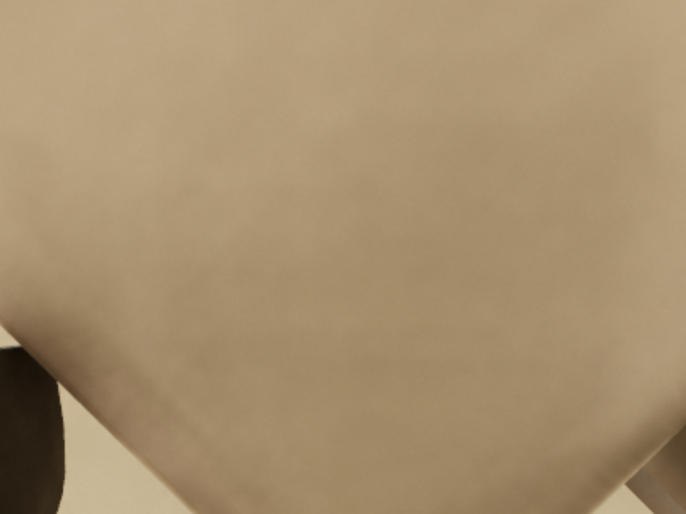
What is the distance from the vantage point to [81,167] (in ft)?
0.203

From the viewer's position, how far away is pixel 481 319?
61 mm

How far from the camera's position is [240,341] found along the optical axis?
62 millimetres

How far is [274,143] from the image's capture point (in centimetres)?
6.1

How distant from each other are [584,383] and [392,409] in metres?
0.014

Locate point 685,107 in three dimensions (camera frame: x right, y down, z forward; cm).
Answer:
(2.4, -1.0, 5.9)

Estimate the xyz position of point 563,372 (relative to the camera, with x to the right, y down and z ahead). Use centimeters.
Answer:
(1.6, 0.8, 6.1)

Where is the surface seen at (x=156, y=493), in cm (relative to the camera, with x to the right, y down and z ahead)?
(-3.9, 5.0, 18.9)

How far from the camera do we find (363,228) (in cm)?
6.1

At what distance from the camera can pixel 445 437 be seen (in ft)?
0.203

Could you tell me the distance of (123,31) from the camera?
0.200ft

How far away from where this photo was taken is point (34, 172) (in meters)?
0.062

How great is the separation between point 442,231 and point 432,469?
1.7 centimetres

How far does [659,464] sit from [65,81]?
0.104 meters

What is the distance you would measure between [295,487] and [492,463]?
0.014 meters

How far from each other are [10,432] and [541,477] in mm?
40

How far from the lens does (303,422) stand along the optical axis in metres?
0.062
